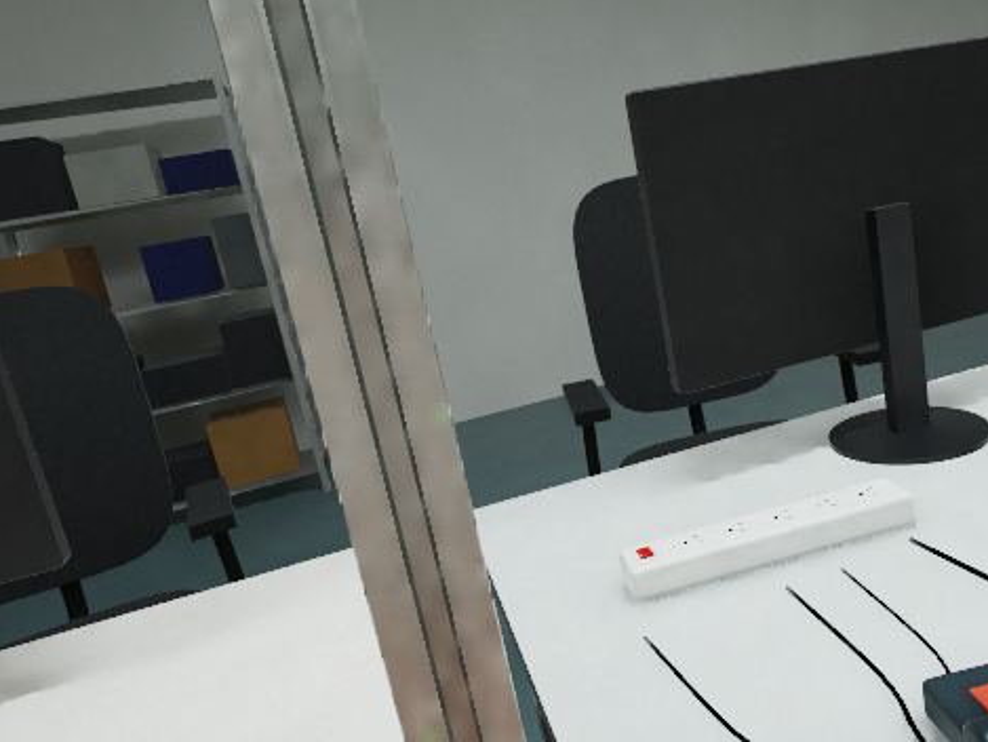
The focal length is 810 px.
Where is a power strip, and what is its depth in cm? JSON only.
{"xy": [736, 544], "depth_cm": 78.0}
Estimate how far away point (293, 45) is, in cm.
24.2
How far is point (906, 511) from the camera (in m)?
0.82
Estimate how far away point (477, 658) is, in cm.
27.7
